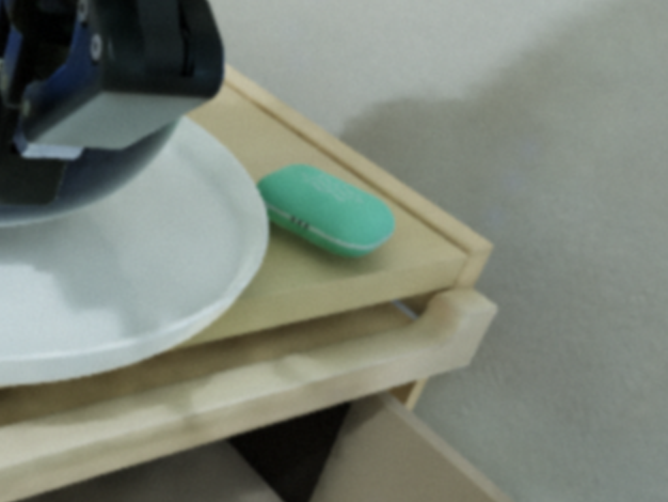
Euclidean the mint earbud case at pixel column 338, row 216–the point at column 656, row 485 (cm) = 26.1
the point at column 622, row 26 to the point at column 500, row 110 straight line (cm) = 7.9
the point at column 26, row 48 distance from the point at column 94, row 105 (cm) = 4.3
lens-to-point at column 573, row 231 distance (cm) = 55.5
